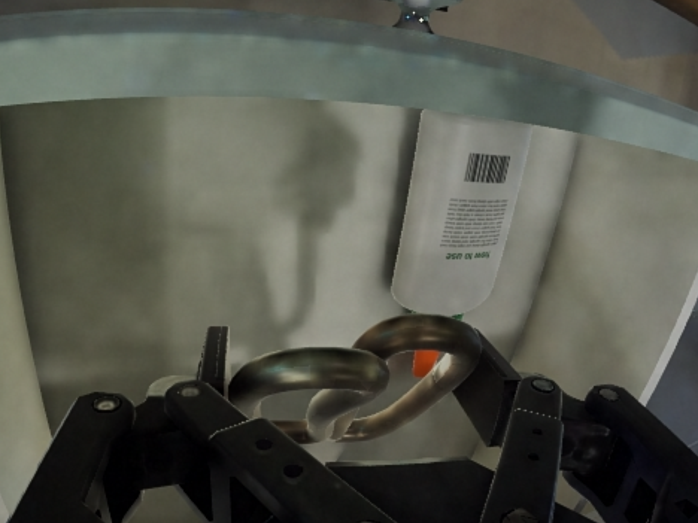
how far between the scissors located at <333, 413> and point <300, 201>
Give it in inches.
Measured point to point, the scissors located at <333, 413> and point <300, 201> are 4.2 in apart.
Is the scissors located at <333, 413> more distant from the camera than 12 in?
no
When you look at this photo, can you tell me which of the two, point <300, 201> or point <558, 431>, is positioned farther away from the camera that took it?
In terms of distance to the camera, between point <300, 201> and point <558, 431> the larger belongs to point <300, 201>.
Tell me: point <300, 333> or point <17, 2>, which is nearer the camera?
In the depth comparison of point <300, 333> and point <17, 2>, the closer one is point <300, 333>.
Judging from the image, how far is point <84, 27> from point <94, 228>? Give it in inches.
Between point <84, 27> and point <94, 228>, the distance is 5.7 in.
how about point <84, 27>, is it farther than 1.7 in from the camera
yes
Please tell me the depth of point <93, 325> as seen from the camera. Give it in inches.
Seen from the camera, point <93, 325> lies at a depth of 8.5 in.
